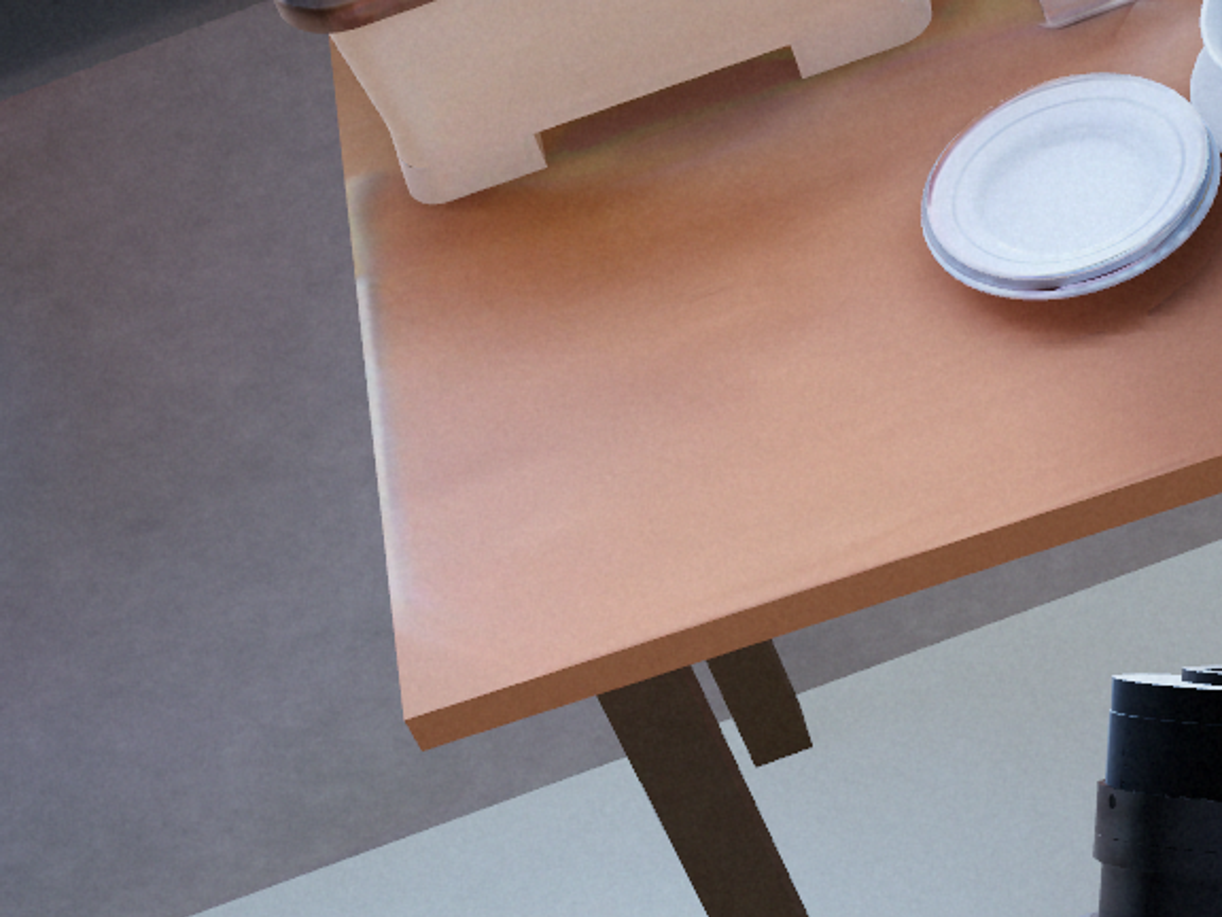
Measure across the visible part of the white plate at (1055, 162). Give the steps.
Physical span ≈ 14.7 cm
Opposite edges: (938, 241), (1196, 112)
Span in pixels = √((1196 - 938)² + (241 - 112)²) = 288 px
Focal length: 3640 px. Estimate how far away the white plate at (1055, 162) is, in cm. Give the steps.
Depth = focal length · physical span / span in pixels = 3640 · 14.7 / 288 = 185.8 cm
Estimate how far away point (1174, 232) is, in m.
1.804
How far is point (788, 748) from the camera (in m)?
2.669
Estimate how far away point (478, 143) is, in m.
1.992
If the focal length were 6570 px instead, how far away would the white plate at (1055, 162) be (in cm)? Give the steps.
Depth = focal length · physical span / span in pixels = 6570 · 14.7 / 288 = 335.3 cm
